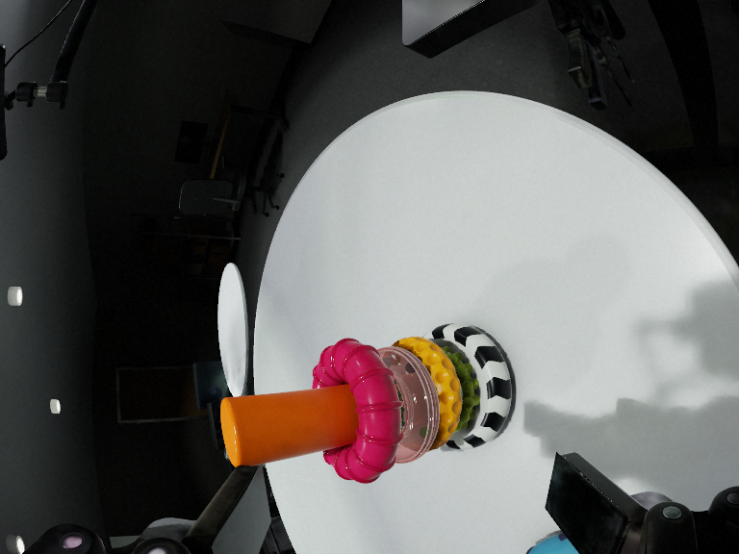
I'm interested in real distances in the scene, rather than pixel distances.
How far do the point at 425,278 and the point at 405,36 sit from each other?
285 mm

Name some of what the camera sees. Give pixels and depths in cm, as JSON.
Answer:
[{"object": "pink ring", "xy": [380, 416], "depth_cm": 17.6}]

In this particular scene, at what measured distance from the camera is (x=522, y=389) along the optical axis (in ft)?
0.757

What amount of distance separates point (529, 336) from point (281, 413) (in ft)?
0.571

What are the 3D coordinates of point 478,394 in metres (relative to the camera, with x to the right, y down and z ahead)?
(0.079, 0.085, 0.235)

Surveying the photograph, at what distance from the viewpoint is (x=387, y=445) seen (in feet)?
0.566

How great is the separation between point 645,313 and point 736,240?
1.100 meters

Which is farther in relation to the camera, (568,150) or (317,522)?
(317,522)

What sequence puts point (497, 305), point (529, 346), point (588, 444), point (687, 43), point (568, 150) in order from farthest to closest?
1. point (687, 43)
2. point (497, 305)
3. point (529, 346)
4. point (568, 150)
5. point (588, 444)

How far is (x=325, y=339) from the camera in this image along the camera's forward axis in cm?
48.2

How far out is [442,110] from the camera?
0.996ft

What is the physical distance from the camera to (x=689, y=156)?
2.298 feet

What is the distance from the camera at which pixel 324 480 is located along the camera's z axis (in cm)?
48.5

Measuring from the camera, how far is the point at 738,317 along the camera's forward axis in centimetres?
11.1

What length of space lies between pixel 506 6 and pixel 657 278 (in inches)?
10.97

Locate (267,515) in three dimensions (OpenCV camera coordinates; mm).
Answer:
(-30, 69, 82)

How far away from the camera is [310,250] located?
0.530 meters

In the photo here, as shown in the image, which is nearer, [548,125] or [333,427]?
[333,427]
